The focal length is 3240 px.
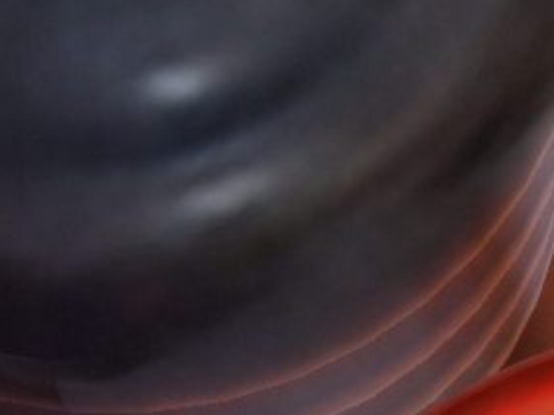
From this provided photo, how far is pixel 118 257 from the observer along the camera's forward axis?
800 mm

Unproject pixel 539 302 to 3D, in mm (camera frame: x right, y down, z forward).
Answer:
(94, 34, 1156)

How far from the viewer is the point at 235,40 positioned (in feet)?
2.583

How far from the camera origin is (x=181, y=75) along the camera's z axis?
2.581 feet

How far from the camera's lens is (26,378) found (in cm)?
84.1

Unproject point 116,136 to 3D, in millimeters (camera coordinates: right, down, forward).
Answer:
(-39, -17, 790)

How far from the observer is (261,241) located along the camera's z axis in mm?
804

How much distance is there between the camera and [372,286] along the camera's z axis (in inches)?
32.66

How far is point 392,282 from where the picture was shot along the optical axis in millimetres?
836

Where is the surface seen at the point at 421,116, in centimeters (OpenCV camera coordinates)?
(3.6, -2.3, 80.8)

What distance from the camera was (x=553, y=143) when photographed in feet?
3.011

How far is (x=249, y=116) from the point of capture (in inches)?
31.19
